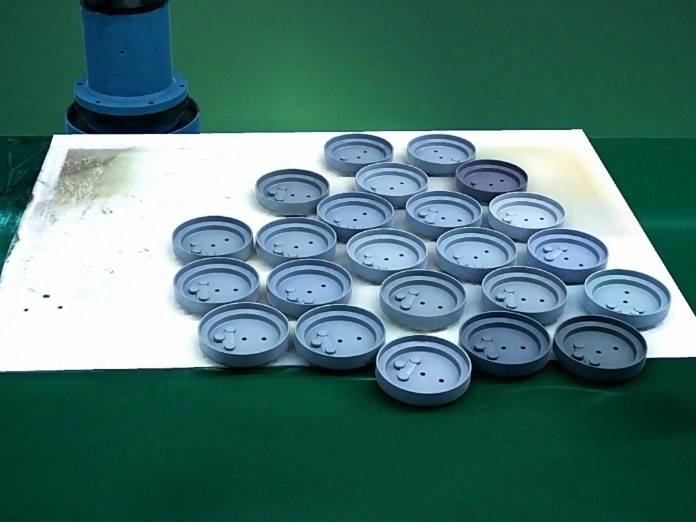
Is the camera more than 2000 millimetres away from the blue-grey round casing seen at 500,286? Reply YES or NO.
NO
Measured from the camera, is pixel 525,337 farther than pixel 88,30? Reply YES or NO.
NO
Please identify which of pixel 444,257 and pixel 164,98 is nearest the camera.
Pixel 444,257
